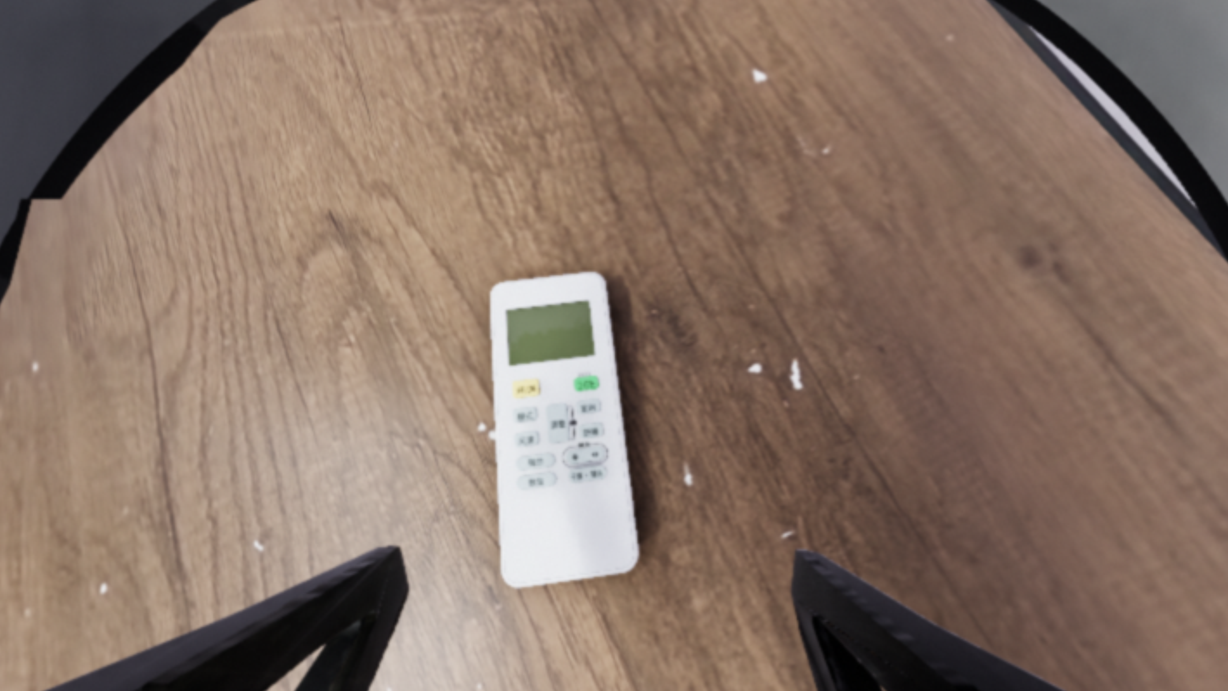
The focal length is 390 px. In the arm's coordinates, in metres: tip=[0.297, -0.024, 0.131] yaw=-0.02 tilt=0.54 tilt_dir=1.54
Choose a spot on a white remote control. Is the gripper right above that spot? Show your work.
White remote control: pixel (549, 445)
Spot straight below the gripper: (611, 536)
Gap right in the image ≈ -0.026 m
Gap up in the image ≈ 0.034 m
Image right, in the arm's axes = (cos(yaw), sin(yaw)) = (cos(-0.02), sin(-0.02)) = (1.000, -0.020)
Image up, in the arm's axes = (-sin(yaw), cos(yaw)) = (0.020, 1.000)
Move = gap right × image right + gap up × image up = -0.026 × (1.000, -0.020) + 0.034 × (0.020, 1.000) = (-0.025, 0.035) m
Target = tip + move = (0.297, -0.024) + (-0.025, 0.035) = (0.272, 0.011) m
Length of the move = √((-0.025)² + 0.035²) = 0.043 m
Lined up (within 0.02 m)? 0.043 ≥ 0.02, so no
